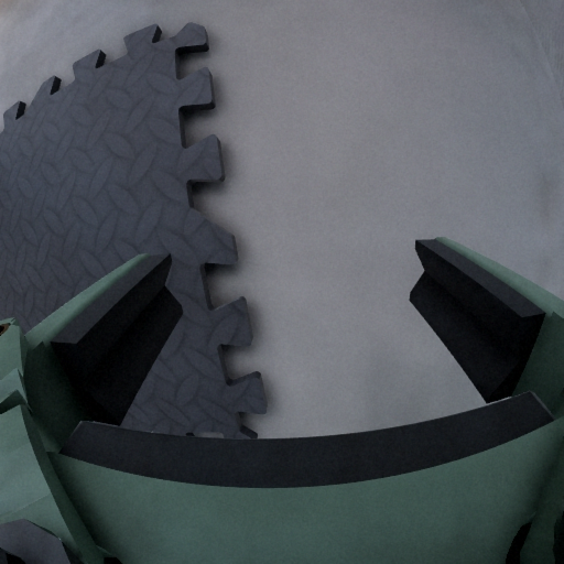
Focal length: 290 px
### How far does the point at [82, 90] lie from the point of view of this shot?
approx. 13.3 cm

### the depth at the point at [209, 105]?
approx. 13.7 cm

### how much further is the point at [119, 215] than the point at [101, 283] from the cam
approx. 8.4 cm

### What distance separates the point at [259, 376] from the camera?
approx. 16.3 cm

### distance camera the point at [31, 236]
approx. 15.1 cm

